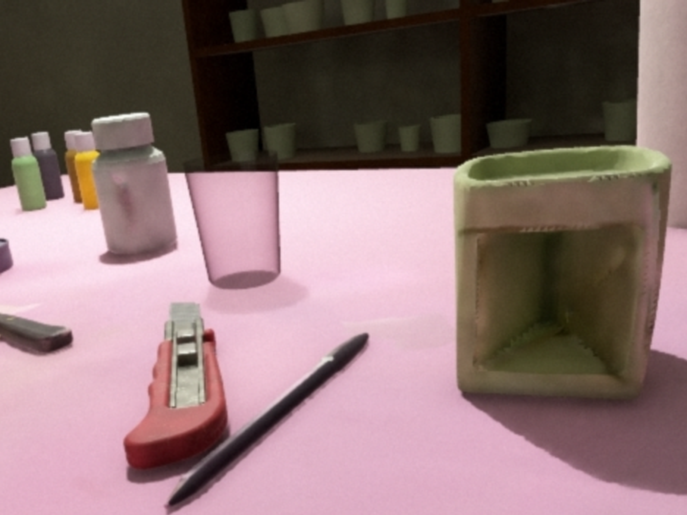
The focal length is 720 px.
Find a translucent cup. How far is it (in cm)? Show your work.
Position in the image: (215, 184)
Edges: (197, 225), (278, 215)
Apparent size = √((278 − 197)² + (225 − 215)²) = 82 px
Physical size ≈ 5.7 cm
Depth = focal length × physical size / apparent size = 720 × 5.7 / 82 = 50.0 cm
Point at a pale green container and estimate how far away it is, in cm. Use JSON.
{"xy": [536, 313], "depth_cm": 34.6}
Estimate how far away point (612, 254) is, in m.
0.288
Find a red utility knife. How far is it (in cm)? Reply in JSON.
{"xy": [182, 391], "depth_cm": 33.1}
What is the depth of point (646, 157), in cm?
29.3
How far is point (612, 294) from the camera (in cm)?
29.1
